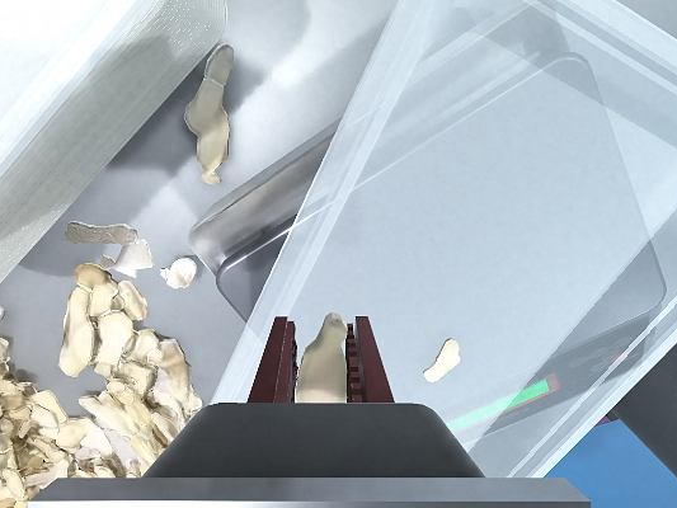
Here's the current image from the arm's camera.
- depth from camera for pixel (70, 329)
- 27 centimeters.
- What's the distance from my viewpoint to pixel (132, 307)?
- 27 centimeters.
- By what amount is pixel (87, 299) deeper than pixel (357, 493)?
- 25 centimeters.
